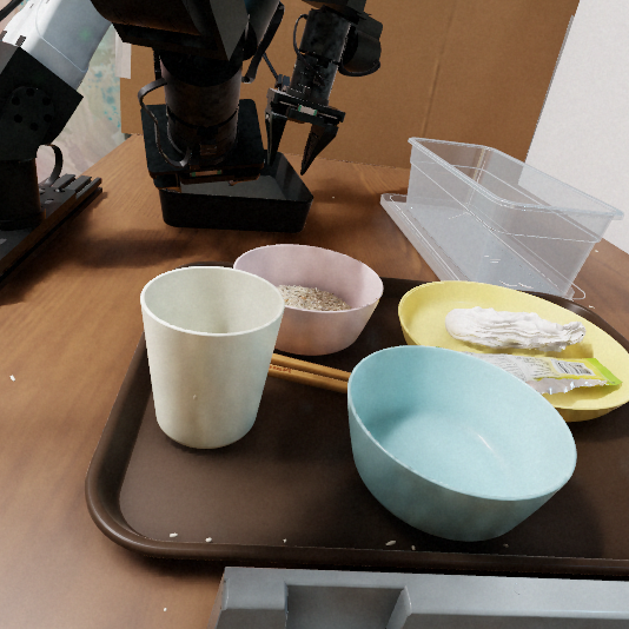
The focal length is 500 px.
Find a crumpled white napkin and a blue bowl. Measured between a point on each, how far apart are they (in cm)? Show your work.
Crumpled white napkin: pixel (548, 336), depth ≈ 40.8 cm
Blue bowl: pixel (412, 451), depth ≈ 29.8 cm
Difference across the image ≈ 14.9 cm
Depth difference = 40.8 - 29.8 = 11.0 cm
Distance = √(difference across the image² + depth difference²) = √(14.9² + 11.0²) = 18.5 cm
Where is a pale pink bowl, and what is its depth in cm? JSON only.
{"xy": [315, 266], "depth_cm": 44.9}
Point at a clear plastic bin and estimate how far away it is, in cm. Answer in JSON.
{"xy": [471, 203], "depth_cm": 52.7}
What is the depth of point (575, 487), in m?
0.295
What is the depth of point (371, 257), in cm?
58.3
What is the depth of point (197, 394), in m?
0.254
